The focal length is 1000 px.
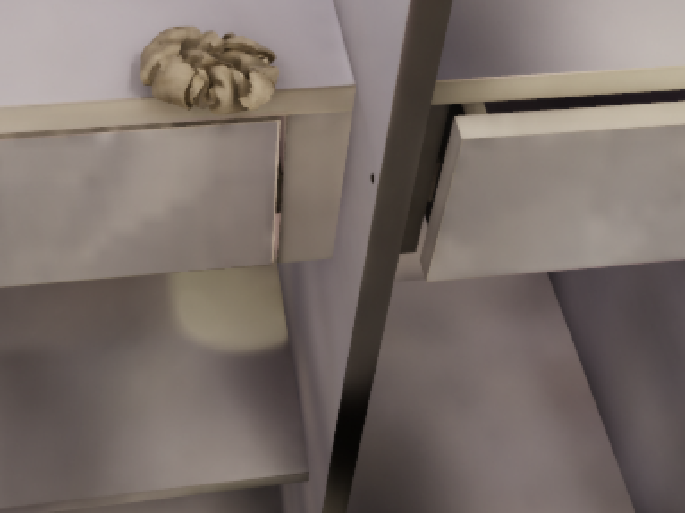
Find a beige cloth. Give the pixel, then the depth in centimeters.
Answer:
(228,65), 61.4 centimeters

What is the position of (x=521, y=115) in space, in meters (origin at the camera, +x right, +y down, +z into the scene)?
(0.123, -0.097, 0.684)

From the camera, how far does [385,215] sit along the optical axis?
2.086ft

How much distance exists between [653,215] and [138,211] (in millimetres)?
391

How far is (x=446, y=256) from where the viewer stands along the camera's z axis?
77.1 cm

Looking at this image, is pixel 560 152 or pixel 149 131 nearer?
pixel 149 131

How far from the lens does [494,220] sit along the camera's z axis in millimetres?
745

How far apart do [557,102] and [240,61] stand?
38.0 centimetres

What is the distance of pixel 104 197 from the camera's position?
0.696 meters

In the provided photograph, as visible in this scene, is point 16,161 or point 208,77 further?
point 16,161

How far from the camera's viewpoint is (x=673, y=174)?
73.6cm

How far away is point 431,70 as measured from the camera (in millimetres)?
539

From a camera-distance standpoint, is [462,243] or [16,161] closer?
[16,161]

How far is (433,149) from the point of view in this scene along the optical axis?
717mm

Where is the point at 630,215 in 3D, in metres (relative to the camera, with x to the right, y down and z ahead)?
(0.220, -0.032, 0.769)

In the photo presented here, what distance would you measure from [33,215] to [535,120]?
0.358 m

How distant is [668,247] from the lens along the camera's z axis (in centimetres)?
81.3

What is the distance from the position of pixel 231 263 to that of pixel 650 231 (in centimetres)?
33.0
